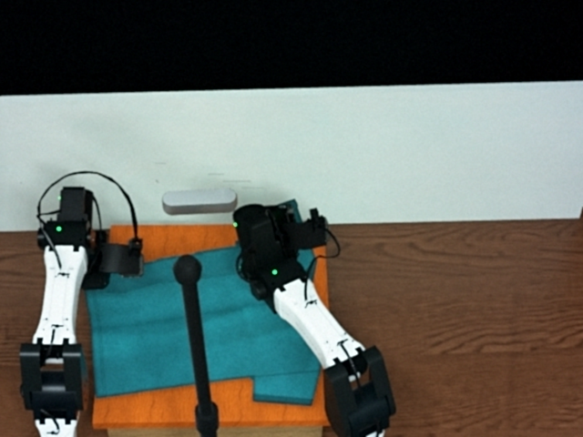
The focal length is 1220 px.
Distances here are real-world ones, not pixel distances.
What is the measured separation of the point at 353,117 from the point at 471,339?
1.640 ft

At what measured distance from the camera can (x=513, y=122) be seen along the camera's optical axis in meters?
2.427

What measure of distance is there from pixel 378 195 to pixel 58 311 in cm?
90.7

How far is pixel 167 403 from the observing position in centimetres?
220.7

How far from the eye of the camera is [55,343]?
182.8 cm

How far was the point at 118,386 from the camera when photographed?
7.297 feet

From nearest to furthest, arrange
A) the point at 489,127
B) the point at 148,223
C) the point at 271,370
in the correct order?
the point at 271,370
the point at 489,127
the point at 148,223

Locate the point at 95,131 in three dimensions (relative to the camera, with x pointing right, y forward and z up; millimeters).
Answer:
(-385, 2390, 171)

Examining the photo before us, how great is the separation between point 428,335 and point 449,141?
0.393 meters

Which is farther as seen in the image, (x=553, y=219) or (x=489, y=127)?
(x=553, y=219)

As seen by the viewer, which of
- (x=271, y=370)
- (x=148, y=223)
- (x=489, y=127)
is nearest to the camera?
(x=271, y=370)

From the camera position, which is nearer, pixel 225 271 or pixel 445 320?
pixel 225 271

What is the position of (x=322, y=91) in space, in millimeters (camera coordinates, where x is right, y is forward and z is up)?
(59, 2352, 245)

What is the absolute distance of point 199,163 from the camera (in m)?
2.469

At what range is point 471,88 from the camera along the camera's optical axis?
236.1 cm

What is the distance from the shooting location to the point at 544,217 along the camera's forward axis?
2.641 meters

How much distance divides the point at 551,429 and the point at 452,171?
1.858ft

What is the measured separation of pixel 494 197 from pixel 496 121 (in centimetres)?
22.2

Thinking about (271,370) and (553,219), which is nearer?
(271,370)

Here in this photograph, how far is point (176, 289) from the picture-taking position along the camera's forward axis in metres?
2.299

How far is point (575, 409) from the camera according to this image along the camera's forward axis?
2.327 m

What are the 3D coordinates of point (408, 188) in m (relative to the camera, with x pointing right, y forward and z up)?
(0.246, 2.555, 0.062)

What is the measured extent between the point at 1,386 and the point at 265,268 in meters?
0.666
